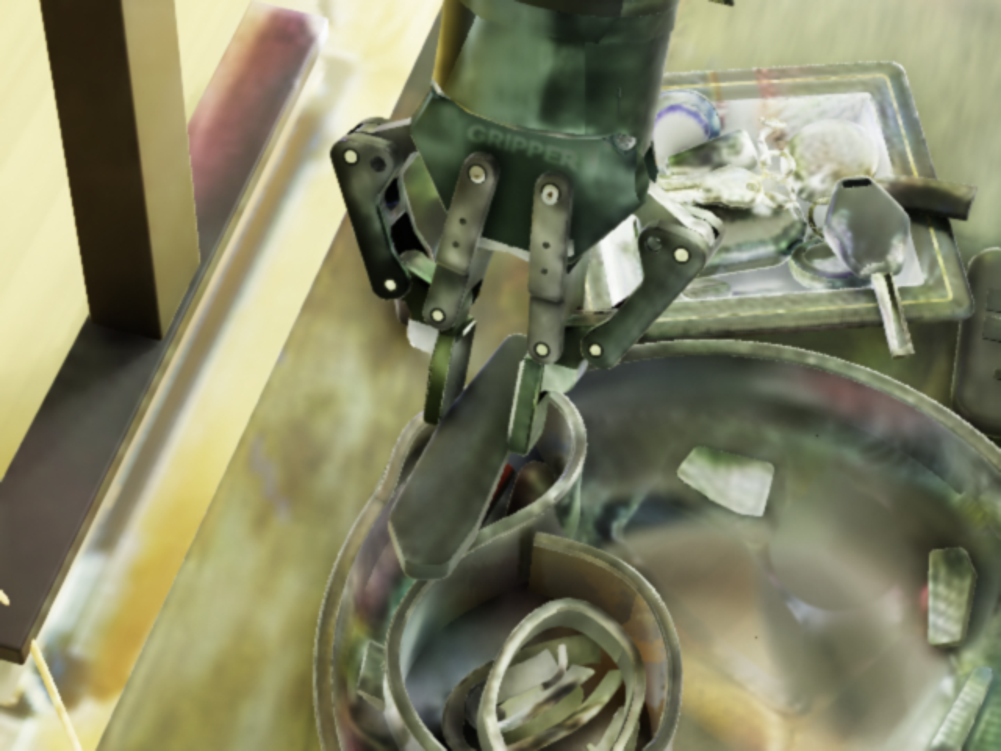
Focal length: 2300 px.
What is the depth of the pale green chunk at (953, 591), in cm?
88.3
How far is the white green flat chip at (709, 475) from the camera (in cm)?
87.2
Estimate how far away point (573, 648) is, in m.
0.84
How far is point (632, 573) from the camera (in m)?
0.82
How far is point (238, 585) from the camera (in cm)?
86.6
